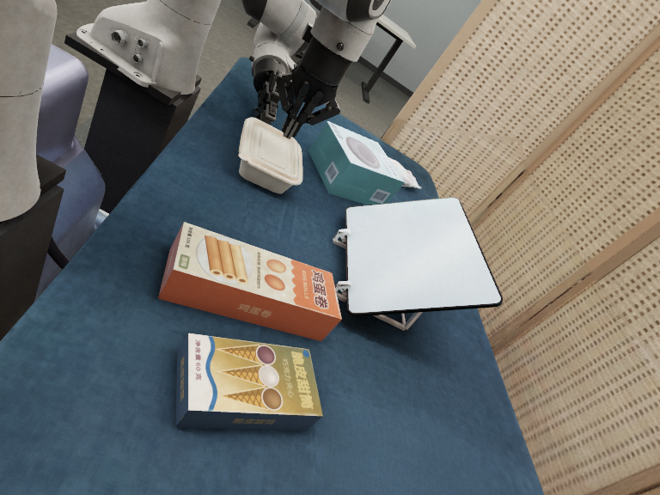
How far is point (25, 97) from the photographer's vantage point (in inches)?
15.02

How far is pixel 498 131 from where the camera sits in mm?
1415

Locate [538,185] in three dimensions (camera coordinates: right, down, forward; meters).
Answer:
(0.704, -0.211, 1.416)

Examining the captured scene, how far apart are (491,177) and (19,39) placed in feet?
4.742

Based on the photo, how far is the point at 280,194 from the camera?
80.2 centimetres

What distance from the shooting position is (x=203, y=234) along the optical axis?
524mm

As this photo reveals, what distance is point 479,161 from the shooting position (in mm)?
1481

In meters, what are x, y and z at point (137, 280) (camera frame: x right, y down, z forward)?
(-0.225, 0.039, 0.489)

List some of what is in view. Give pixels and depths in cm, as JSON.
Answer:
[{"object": "beige container", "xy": [260, 179], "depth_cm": 76.4}, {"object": "whiteboard", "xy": [431, 241], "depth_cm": 72.3}, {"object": "teal box", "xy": [360, 170], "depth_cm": 89.3}]

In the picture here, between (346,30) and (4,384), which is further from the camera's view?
(346,30)

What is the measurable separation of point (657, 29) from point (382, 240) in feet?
3.796

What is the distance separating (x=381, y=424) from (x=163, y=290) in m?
0.318

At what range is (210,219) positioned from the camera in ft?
2.091

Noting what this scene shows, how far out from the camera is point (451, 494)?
0.524 metres

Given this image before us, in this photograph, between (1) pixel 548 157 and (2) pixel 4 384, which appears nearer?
(2) pixel 4 384

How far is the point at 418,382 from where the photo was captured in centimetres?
63.9

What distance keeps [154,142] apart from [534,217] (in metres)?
1.160

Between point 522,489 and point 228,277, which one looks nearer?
point 228,277
